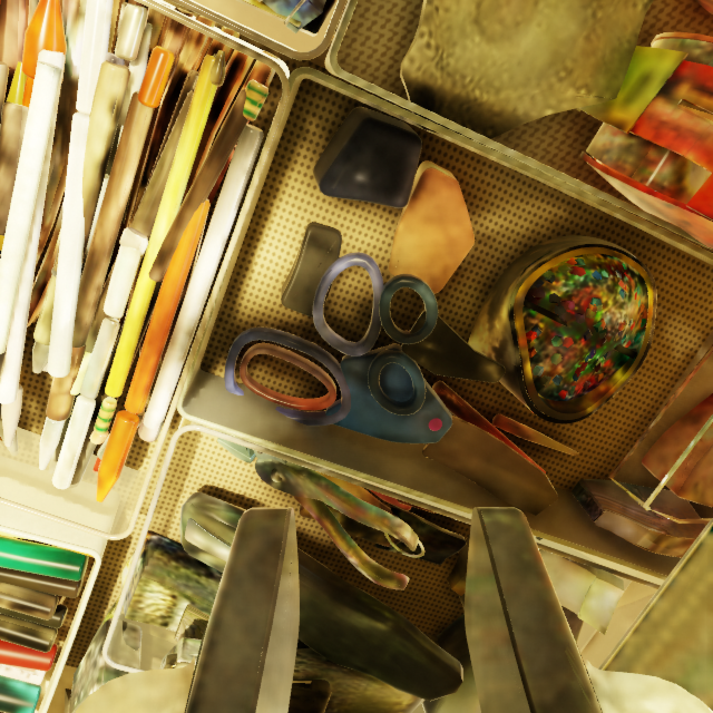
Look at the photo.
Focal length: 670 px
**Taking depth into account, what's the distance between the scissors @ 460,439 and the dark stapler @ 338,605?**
It's about 106 mm.

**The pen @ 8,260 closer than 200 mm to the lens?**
No.

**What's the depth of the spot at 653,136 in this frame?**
That's 240 mm.

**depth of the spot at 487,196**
Looks like 306 mm.

